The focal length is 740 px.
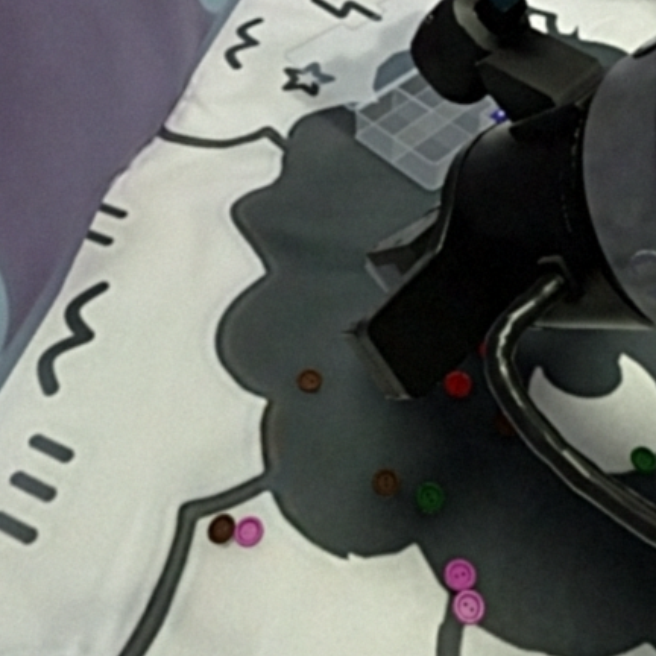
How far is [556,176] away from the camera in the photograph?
0.171 m

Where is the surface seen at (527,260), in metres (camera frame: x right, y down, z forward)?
(0.054, -0.018, 0.189)

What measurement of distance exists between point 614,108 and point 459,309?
80 mm

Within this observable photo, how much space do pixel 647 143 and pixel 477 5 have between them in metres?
0.070

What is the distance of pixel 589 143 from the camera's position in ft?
0.506

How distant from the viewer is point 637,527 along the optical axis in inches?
6.44

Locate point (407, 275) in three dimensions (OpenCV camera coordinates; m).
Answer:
(0.025, -0.016, 0.212)

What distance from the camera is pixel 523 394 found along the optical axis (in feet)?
0.559

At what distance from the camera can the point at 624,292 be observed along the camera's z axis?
0.543 ft

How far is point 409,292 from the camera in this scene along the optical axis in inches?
8.17

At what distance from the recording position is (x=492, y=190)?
0.644 feet

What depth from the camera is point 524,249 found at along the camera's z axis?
0.617 feet

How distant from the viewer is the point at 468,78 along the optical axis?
0.192m

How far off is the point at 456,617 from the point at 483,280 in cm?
13.9

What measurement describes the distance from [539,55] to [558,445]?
0.098 meters

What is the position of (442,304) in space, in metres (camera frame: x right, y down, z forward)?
(0.035, -0.008, 0.212)
